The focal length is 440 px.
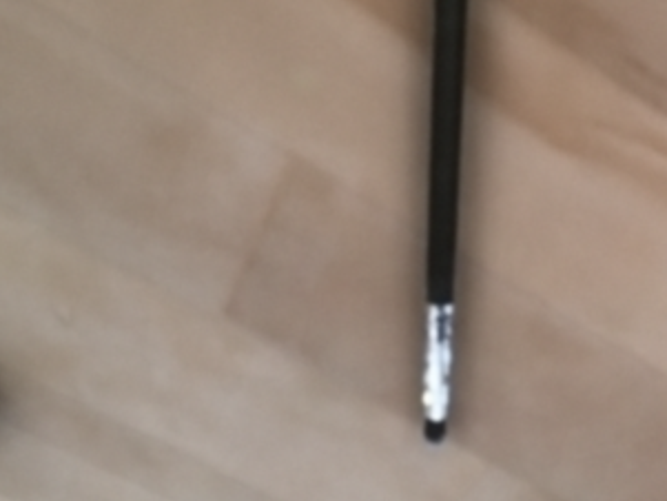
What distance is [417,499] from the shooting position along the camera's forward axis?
11.8 centimetres

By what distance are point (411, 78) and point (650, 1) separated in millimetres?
44

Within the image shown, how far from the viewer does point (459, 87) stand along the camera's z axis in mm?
75

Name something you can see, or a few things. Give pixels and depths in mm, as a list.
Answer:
- thin makeup brush (453,63): 73 mm

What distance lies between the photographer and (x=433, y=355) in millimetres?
94

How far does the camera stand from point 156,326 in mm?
122

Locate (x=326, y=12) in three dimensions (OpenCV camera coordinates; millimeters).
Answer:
(1, -44, 84)

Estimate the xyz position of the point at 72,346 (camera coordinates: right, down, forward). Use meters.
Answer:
(-0.058, 0.023, 0.132)

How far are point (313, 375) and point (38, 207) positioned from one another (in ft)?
0.23

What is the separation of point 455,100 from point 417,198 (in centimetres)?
2.2

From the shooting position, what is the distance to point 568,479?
102 mm

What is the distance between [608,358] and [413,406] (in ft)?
0.16

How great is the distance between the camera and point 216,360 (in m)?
0.12

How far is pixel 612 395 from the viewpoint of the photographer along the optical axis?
0.09 m

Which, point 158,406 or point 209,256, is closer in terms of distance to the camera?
point 209,256

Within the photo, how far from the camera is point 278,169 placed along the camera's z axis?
0.321ft
